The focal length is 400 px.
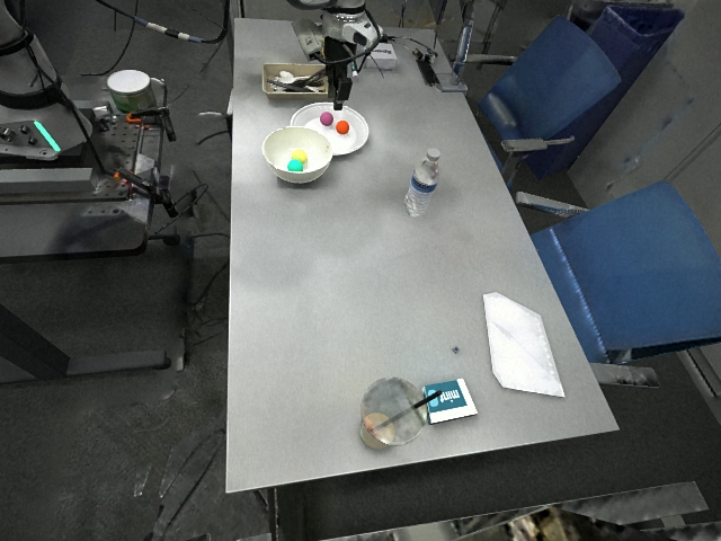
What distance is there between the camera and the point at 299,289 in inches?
34.67

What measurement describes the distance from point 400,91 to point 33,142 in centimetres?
100.8

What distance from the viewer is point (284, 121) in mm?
1175

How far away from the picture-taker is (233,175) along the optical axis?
103.5 centimetres

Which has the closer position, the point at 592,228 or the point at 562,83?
the point at 592,228

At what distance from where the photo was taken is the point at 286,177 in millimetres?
985

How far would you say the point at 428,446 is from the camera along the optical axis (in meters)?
0.74

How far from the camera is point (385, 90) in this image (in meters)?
1.32

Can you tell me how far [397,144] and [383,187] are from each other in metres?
0.18

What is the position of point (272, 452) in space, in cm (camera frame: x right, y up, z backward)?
(-15.3, -31.5, -69.9)

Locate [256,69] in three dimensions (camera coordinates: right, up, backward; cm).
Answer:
(-33.4, 64.4, -129.3)

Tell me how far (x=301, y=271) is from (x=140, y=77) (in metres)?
0.74

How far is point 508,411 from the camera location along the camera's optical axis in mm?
794

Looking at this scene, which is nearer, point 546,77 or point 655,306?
point 655,306

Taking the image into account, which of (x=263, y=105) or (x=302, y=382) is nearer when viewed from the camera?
(x=302, y=382)

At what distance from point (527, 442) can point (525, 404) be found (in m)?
0.07

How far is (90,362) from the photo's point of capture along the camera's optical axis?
4.476 ft
